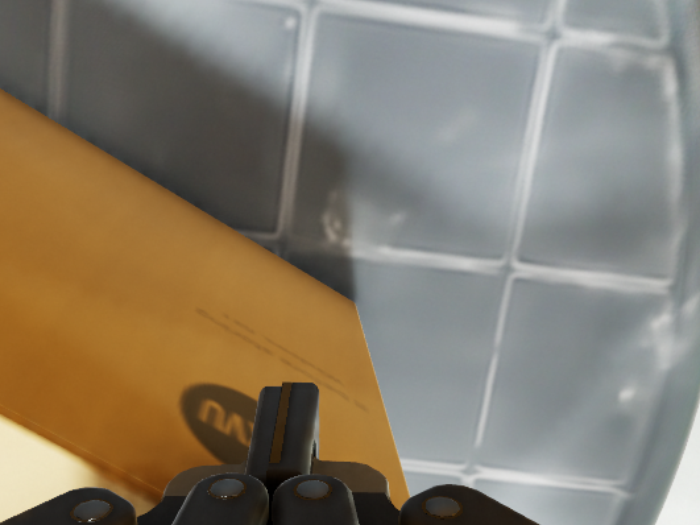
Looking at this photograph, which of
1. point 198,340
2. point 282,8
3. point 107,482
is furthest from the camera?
point 282,8

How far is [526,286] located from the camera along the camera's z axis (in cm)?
37.4

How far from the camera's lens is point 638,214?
36.7 centimetres

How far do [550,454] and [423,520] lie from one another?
302 mm

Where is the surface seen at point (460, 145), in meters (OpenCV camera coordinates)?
(0.047, -0.050, 0.356)

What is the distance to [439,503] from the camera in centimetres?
11.5

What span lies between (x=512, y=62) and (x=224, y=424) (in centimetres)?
22.4

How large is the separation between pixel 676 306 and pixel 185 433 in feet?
0.91

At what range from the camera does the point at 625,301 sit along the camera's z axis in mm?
377

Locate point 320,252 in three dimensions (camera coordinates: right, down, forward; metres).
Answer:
(-0.013, -0.004, 0.366)

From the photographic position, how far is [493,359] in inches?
15.03

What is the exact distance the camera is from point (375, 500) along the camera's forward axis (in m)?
0.13

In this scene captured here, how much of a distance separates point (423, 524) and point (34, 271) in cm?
12.8

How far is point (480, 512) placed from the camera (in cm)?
11.3

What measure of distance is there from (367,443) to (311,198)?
0.16m

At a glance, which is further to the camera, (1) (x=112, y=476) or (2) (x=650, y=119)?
(2) (x=650, y=119)

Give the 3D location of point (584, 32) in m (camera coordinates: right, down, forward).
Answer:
(0.098, -0.096, 0.346)

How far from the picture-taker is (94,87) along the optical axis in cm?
34.4

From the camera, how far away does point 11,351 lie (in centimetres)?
15.9

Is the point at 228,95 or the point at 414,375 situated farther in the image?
the point at 414,375

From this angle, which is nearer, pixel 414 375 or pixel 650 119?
pixel 650 119

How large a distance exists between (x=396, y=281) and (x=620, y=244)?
10.1cm

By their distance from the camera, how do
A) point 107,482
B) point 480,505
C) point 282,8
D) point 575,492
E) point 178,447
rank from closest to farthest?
point 480,505
point 107,482
point 178,447
point 282,8
point 575,492
